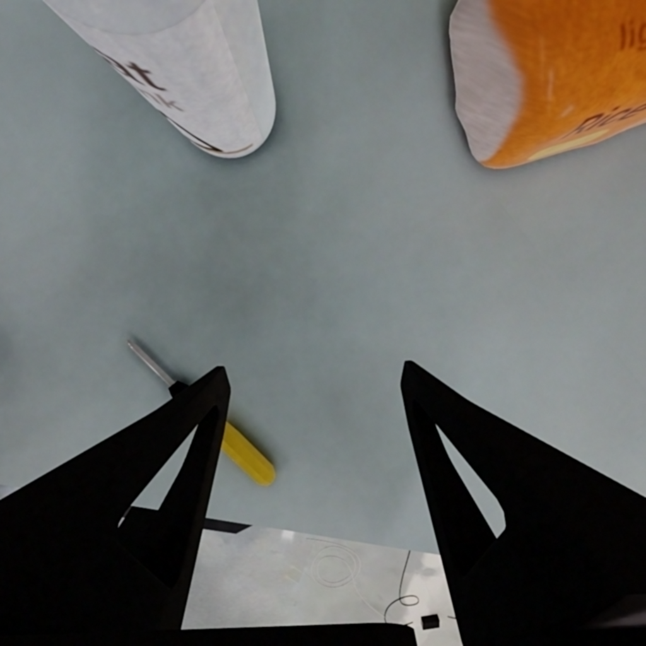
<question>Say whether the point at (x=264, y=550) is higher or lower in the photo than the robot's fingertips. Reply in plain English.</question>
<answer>In the photo, the point at (x=264, y=550) appears lower than the robot's fingertips.</answer>
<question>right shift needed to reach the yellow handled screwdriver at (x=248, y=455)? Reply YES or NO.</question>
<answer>NO</answer>
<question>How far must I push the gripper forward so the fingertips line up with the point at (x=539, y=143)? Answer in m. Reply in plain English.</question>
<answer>0.105 m from the fingertips.</answer>
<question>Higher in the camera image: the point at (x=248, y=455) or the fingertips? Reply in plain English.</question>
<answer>The fingertips are higher in the camera image.</answer>
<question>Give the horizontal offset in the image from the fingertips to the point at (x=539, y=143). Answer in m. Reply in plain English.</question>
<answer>Just about 0.129 m to the right.</answer>
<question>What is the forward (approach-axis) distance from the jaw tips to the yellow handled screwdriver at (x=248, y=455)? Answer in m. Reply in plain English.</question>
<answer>Roughly 0.052 m.</answer>
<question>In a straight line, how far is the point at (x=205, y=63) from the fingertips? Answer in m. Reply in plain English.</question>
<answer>0.117 m from the fingertips.</answer>
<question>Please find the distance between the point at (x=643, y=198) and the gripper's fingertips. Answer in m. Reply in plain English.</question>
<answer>Looks like 0.298 m.</answer>
